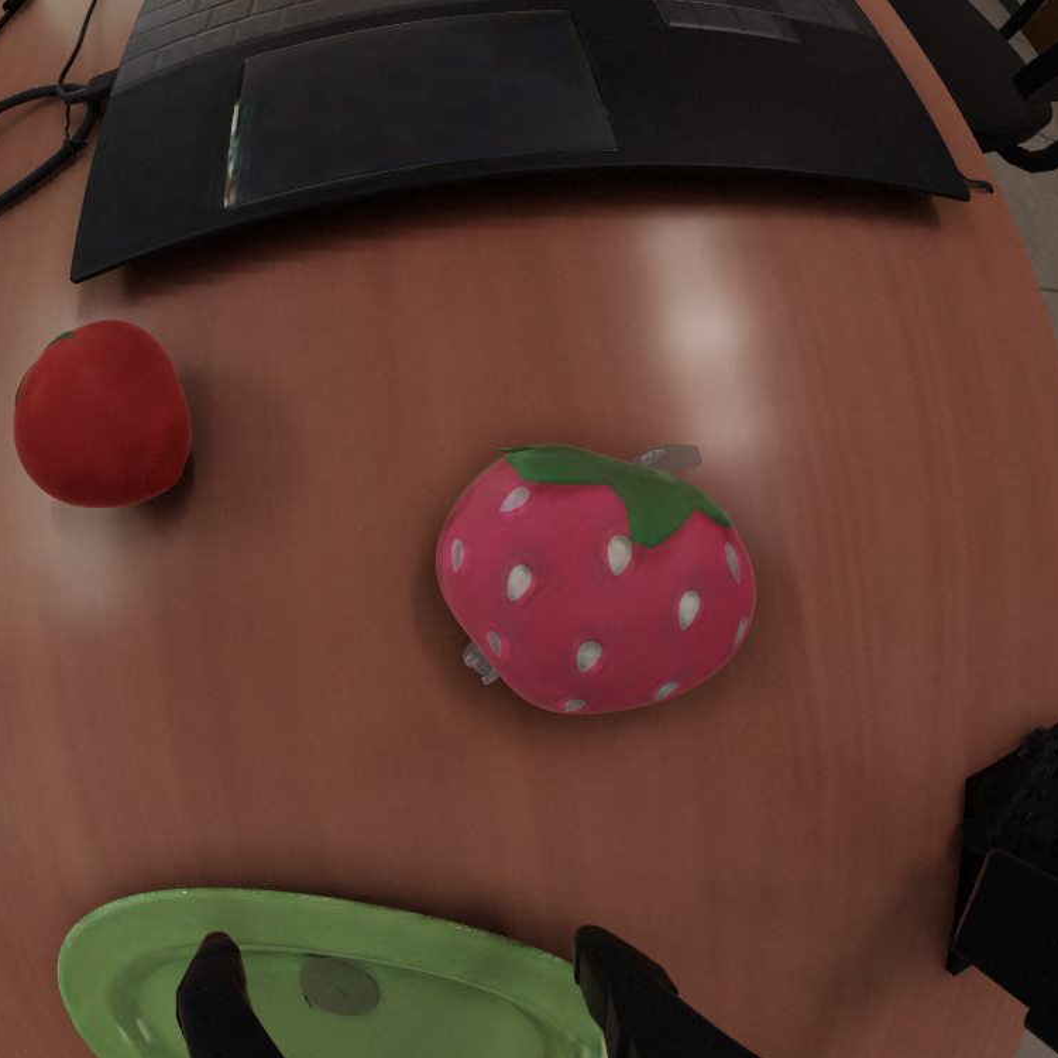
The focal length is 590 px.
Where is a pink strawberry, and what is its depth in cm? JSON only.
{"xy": [651, 597], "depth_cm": 11.7}
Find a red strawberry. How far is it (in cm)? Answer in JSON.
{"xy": [133, 421], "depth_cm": 12.1}
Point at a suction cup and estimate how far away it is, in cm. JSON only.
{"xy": [320, 974], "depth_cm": 14.3}
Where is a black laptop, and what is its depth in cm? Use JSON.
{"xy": [367, 0], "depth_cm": 15.4}
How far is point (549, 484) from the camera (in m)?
0.125
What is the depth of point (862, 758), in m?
0.159
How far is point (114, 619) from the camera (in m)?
0.155
